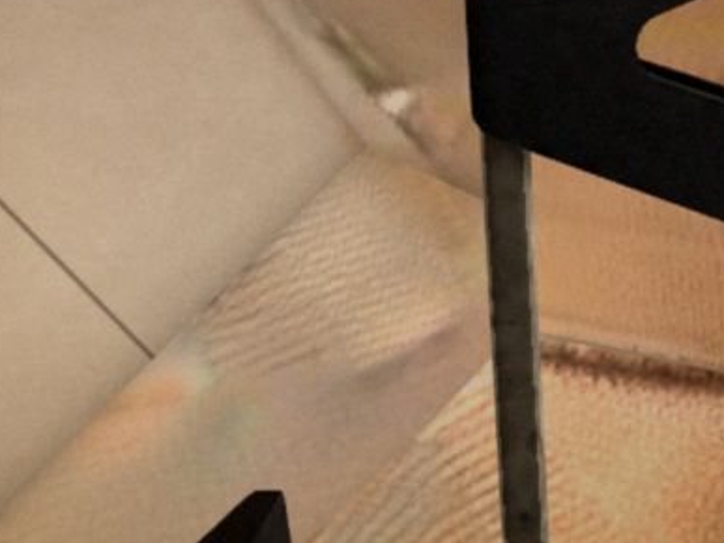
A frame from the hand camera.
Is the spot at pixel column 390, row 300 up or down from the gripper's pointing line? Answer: Move the gripper down.
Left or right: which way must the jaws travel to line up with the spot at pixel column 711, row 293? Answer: That's right.
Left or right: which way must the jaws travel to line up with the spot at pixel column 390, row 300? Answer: That's left.
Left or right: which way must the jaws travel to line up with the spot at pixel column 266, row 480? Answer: That's left.
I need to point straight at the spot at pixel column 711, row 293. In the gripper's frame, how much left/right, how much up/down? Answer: The gripper should go 5.2 cm right and 7.4 cm down.
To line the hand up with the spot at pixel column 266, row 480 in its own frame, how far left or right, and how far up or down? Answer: Aligning the claw with the spot at pixel column 266, row 480 in the gripper's frame takes 8.1 cm left and 17.0 cm down.
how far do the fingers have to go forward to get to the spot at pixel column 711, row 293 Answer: 16.1 cm.
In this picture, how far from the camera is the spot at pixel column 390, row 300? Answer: Roughly 38.5 cm.
